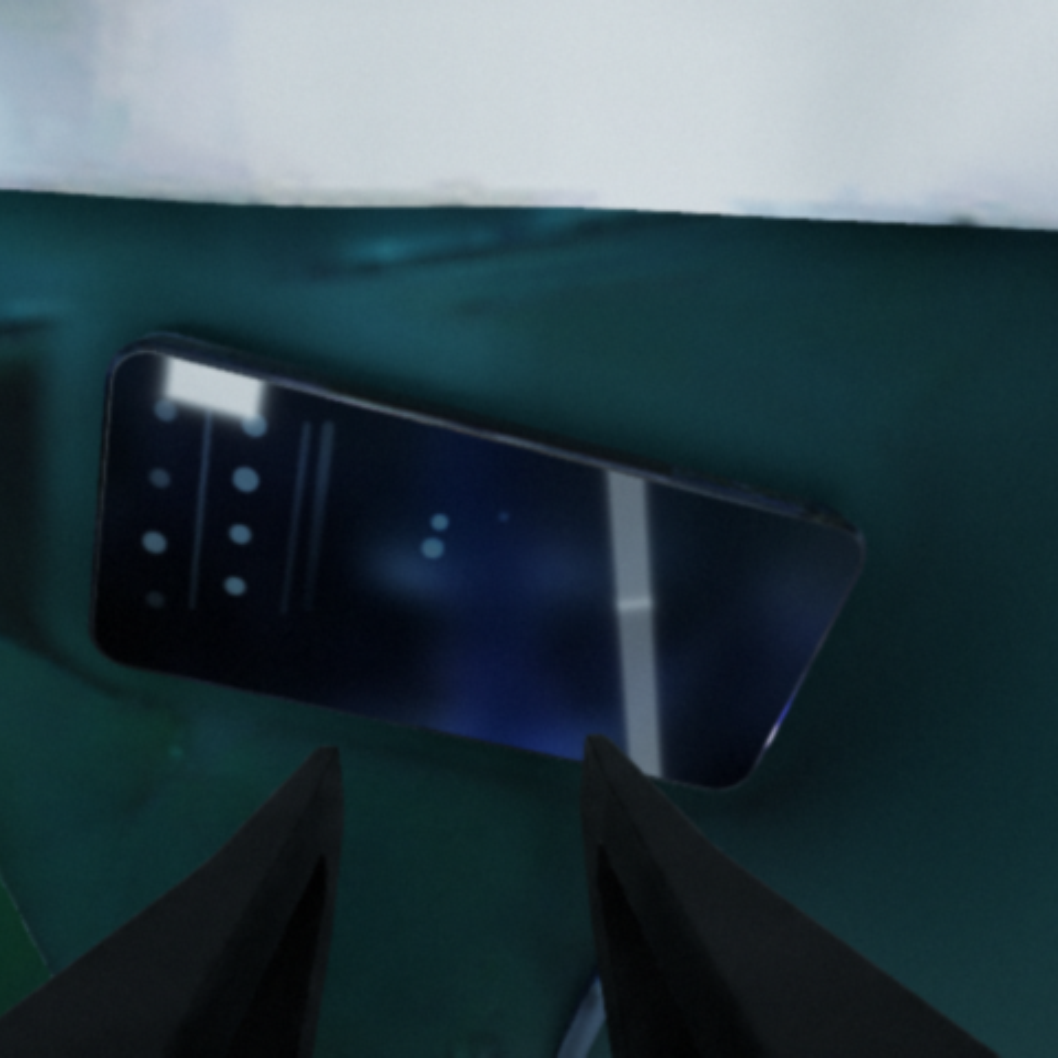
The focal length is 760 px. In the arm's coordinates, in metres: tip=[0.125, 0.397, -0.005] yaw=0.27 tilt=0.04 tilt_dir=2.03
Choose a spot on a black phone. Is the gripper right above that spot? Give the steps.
Black phone: at (450, 547)
Where the gripper would land: (464, 584)
Gap right in the image ≈ -0.003 m
Gap up in the image ≈ 0.009 m
Image right, in the arm's axes = (cos(yaw), sin(yaw)) = (cos(0.27), sin(0.27)) = (0.964, 0.267)
Image up, in the arm's axes = (-sin(yaw), cos(yaw)) = (-0.267, 0.964)
Move = gap right × image right + gap up × image up = -0.003 × (0.964, 0.267) + 0.009 × (-0.267, 0.964) = (-0.005, 0.008) m
New position = tip + move = (0.125, 0.397) + (-0.005, 0.008) = (0.120, 0.405) m
Length of the move = √((-0.005)² + 0.008²) = 0.009 m
Lined up (within 0.02 m)? 0.009 < 0.02, so yes
